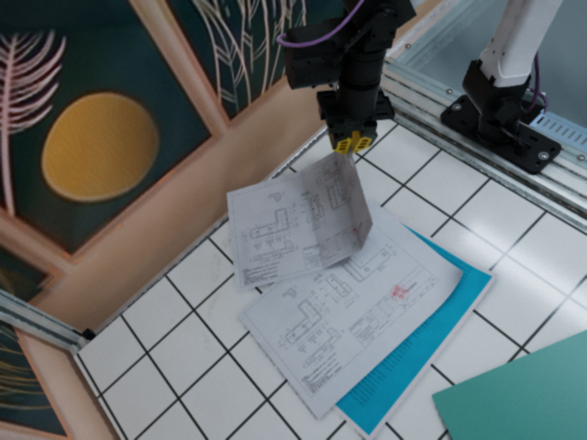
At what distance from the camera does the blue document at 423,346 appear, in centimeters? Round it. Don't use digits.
Seventy centimetres
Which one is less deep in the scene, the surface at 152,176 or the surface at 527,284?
The surface at 527,284
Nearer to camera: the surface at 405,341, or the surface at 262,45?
The surface at 405,341
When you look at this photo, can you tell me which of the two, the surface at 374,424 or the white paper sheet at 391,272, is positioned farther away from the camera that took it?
The white paper sheet at 391,272
